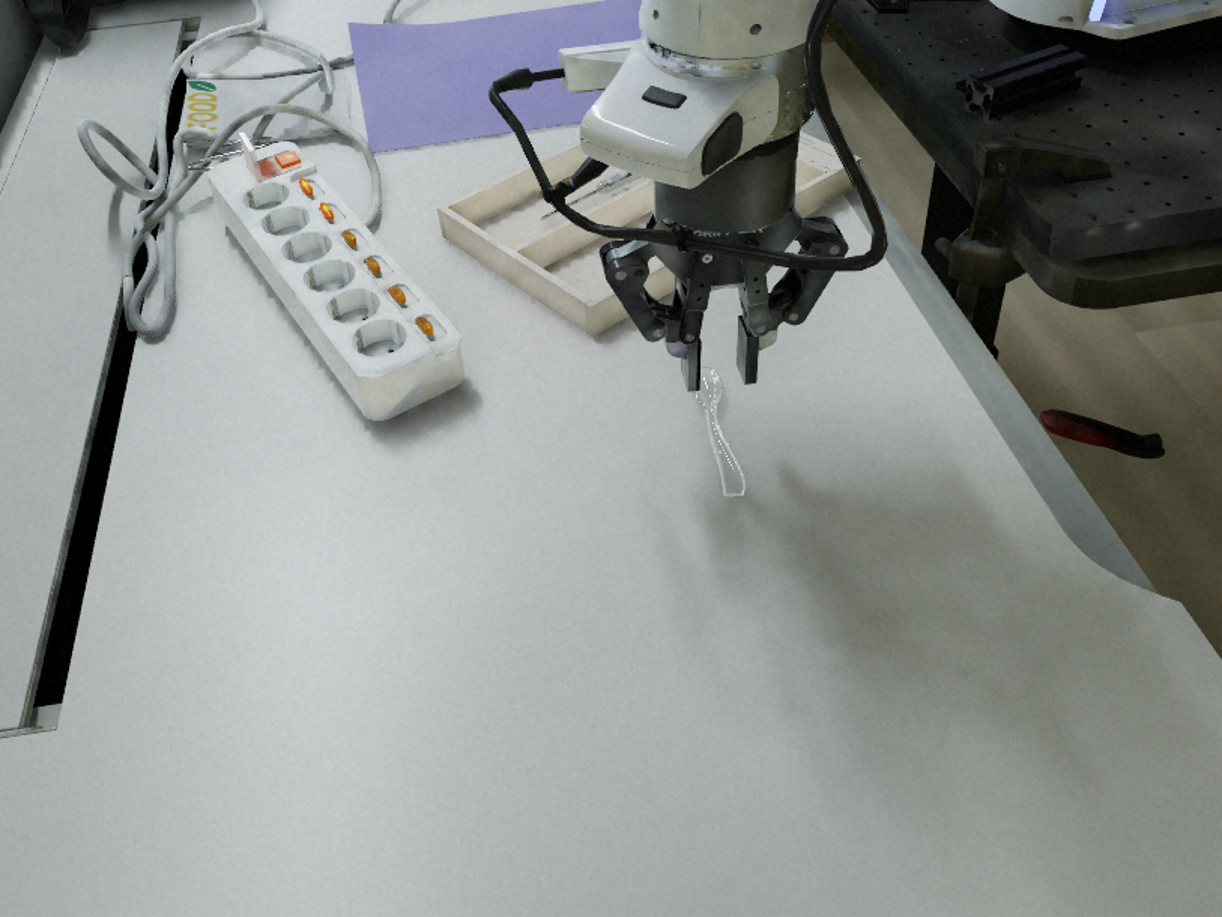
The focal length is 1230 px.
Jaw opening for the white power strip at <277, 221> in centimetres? 8 cm
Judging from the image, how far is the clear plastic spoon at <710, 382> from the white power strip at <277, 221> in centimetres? 36 cm
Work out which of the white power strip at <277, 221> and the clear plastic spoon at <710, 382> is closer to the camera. the clear plastic spoon
